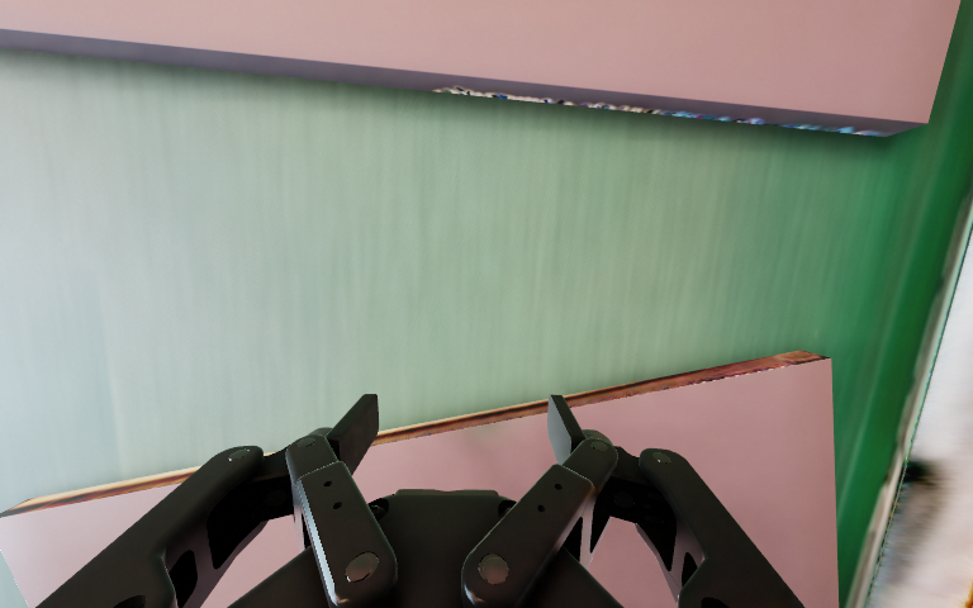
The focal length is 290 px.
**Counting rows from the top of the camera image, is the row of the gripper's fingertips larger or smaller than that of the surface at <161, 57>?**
larger

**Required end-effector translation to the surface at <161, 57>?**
19.0 centimeters to the left, then 20.0 centimeters up, then 5.2 centimeters forward

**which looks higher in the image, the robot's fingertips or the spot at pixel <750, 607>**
the robot's fingertips

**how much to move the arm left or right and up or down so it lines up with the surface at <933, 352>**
35.8 centimeters to the right, then 0.5 centimeters up

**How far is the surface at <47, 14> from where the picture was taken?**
16.4 centimeters

